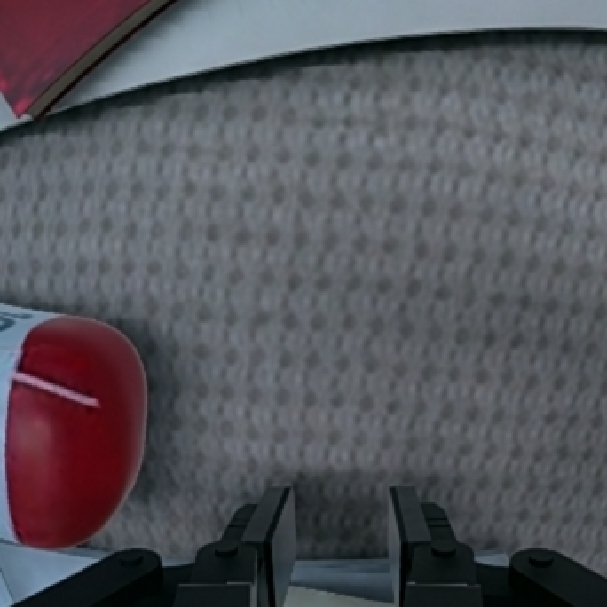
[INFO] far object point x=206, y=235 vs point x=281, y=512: Point x=206, y=235.
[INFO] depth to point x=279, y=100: 14.2cm.
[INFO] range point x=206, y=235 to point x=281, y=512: 7.2cm.
